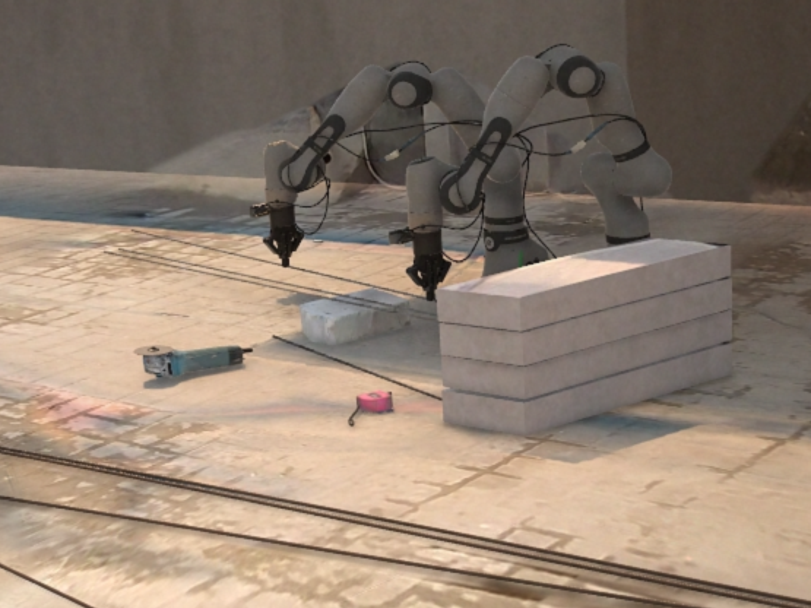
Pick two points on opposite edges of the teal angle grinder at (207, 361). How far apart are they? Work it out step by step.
True size: about 25.3 cm
Opposite edges: (143, 361), (242, 361)
Apparent size = 242 - 143 = 99 px
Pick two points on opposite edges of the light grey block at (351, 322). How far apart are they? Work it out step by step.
True size: about 28.8 cm
Opposite edges: (301, 322), (410, 322)
Apparent size = 410 - 301 = 109 px
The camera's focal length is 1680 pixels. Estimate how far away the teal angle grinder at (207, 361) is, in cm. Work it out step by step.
Distance from the camera = focal length * true size / apparent size = 1680 * 25.3 / 99 = 429.3 cm
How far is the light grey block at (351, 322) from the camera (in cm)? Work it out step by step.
Distance from the camera = focal length * true size / apparent size = 1680 * 28.8 / 109 = 443.9 cm
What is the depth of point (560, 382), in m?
3.53
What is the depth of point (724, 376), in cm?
378.5
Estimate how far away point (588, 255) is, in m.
3.72
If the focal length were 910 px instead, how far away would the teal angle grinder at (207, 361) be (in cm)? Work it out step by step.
Distance from the camera = focal length * true size / apparent size = 910 * 25.3 / 99 = 232.6 cm
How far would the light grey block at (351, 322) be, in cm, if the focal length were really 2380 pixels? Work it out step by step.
Distance from the camera = focal length * true size / apparent size = 2380 * 28.8 / 109 = 628.8 cm
